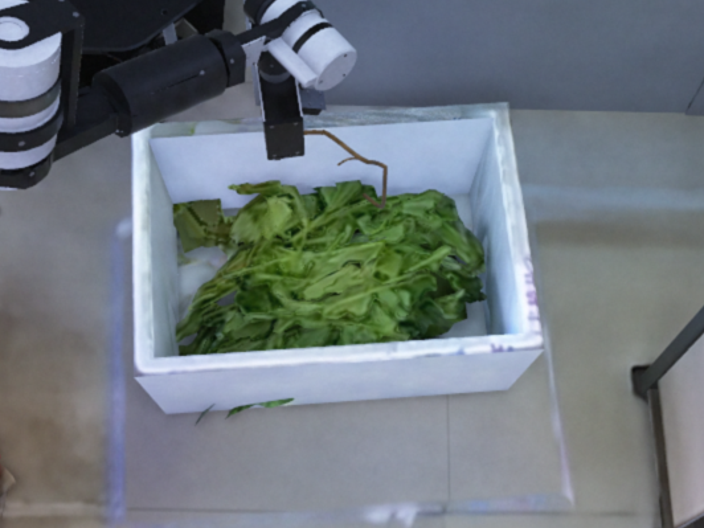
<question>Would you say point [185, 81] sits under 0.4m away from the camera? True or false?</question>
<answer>false</answer>
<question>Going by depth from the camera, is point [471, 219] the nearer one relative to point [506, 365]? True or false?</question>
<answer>false</answer>
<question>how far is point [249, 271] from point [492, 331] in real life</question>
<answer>They're about 0.4m apart.</answer>
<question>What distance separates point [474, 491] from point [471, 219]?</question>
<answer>About 0.5m.</answer>
